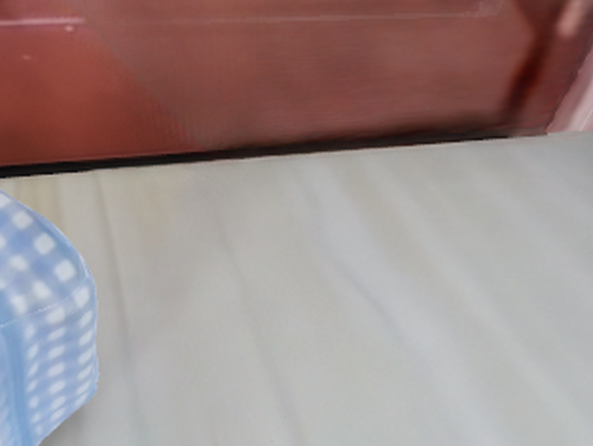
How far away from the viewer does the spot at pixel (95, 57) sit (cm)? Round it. 59 centimetres
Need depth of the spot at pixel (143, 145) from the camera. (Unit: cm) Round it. 69 centimetres
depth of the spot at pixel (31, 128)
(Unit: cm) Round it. 62 centimetres
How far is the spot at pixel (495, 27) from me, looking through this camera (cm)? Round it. 76 centimetres
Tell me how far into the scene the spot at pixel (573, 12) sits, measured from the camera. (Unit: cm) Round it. 79 centimetres
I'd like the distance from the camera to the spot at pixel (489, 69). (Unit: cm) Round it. 81 centimetres
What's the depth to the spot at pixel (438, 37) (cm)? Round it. 74 centimetres
